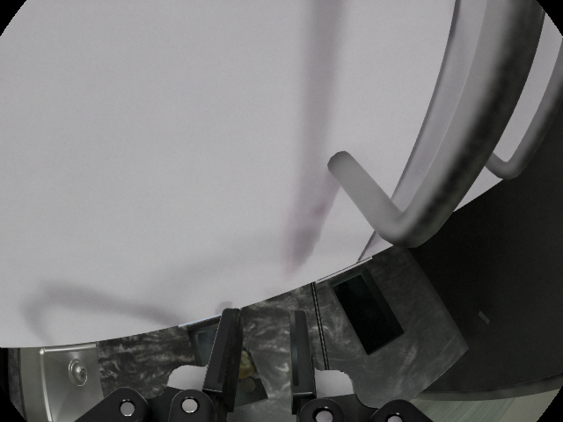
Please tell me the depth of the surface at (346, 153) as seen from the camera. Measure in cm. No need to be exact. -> 6 cm.
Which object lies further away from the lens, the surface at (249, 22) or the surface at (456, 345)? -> The surface at (456, 345).
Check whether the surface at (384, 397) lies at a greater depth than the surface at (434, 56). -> Yes.
